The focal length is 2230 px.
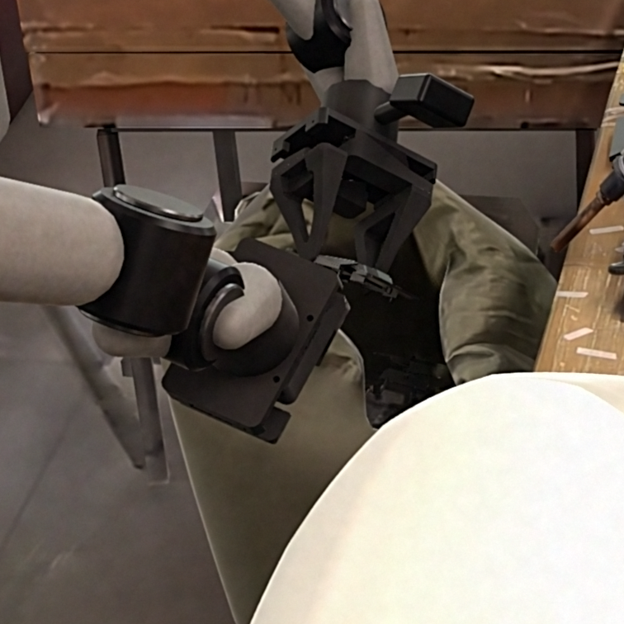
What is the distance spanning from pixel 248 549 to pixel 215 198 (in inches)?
40.50

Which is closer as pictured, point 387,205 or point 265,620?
point 265,620

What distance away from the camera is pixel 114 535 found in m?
2.41

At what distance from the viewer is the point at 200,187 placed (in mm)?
3147

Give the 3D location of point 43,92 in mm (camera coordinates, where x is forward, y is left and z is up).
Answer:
(2272, 272, 222)

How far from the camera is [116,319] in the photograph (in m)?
1.08

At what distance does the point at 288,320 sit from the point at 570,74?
3.246 feet

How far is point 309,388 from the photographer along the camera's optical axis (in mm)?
1809

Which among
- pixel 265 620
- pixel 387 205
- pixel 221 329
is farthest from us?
pixel 387 205

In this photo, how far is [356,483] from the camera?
78.4cm

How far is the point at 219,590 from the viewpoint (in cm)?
230.7

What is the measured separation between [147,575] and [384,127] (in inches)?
36.14

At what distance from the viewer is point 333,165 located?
4.930 ft

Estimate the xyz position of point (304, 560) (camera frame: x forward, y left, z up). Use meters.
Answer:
(0.757, 0.003, -0.084)

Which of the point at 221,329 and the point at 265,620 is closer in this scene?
the point at 265,620

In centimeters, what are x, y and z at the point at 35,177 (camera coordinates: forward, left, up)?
(322.7, 39.8, 19.4)

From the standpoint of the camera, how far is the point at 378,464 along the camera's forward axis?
0.78m

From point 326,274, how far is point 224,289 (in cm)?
13.1

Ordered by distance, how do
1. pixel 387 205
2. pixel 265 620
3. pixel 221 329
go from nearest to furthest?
pixel 265 620, pixel 221 329, pixel 387 205

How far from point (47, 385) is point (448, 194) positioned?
852 millimetres

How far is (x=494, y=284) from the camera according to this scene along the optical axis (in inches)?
76.33

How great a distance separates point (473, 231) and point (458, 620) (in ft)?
4.24
